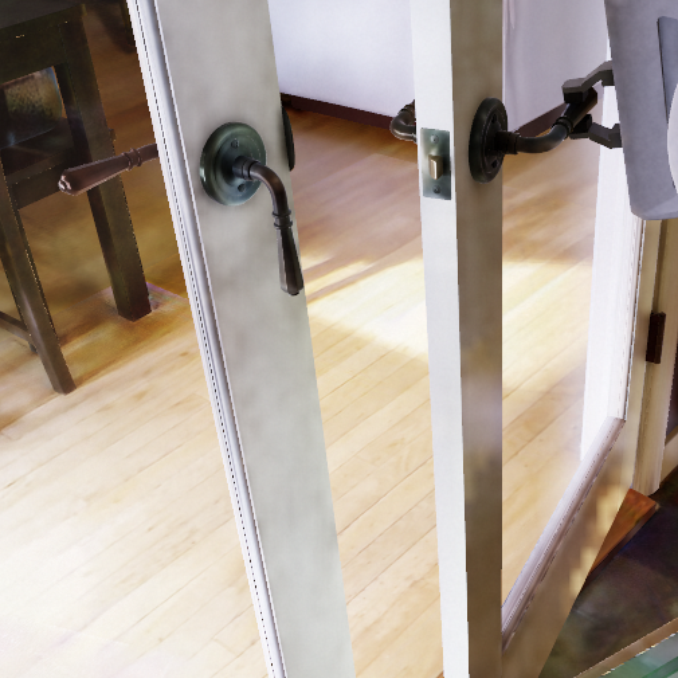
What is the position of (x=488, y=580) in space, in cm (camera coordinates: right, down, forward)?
(16.9, 27.4, 110.7)

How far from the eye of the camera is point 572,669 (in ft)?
4.946

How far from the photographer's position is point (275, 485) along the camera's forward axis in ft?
3.373

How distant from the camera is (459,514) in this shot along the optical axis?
99.3 centimetres

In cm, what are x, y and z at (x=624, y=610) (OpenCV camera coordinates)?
(47.1, 44.7, 160.1)

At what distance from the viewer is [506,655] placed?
1.250 meters

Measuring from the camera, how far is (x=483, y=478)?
40.21 inches

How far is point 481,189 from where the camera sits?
0.862 meters

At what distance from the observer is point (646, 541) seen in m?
1.732

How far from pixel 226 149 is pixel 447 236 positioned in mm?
195

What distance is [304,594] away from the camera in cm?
112.3

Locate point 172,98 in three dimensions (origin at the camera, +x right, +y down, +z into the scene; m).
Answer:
(-0.128, -0.183, 0.800)

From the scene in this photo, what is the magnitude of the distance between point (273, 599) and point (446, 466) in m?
0.266

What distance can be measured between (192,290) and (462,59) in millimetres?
298

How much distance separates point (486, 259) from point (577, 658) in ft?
2.880

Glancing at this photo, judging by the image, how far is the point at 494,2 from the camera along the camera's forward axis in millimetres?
812
